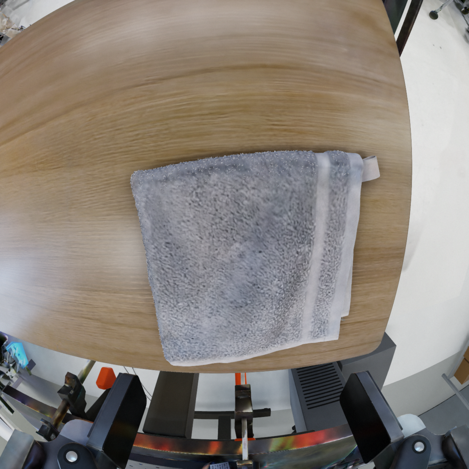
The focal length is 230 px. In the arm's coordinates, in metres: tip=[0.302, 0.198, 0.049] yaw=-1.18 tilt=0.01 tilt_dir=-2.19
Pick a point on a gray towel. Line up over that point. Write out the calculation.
Gray towel: at (268, 255)
Going straight down, the gripper lands at: (240, 288)
Error right in the picture: about 0.019 m
Error up in the picture: about 0.028 m
Picture right, in the arm's axes = (cos(yaw), sin(yaw)) = (cos(-1.18), sin(-1.18)) = (0.381, -0.925)
Picture up, in the arm's axes = (-sin(yaw), cos(yaw)) = (0.925, 0.381)
Move = error right * picture right + error up * picture up = 0.019 * (0.381, -0.925) + 0.028 * (0.925, 0.381) = (0.033, -0.007) m
Goal = tip + move = (0.302, 0.198) + (0.033, -0.007) = (0.335, 0.191) m
Distance to move = sqrt(0.033^2 + (-0.007)^2) = 0.034 m
Already lined up (within 0.02 m)? 0.034 >= 0.02, so no
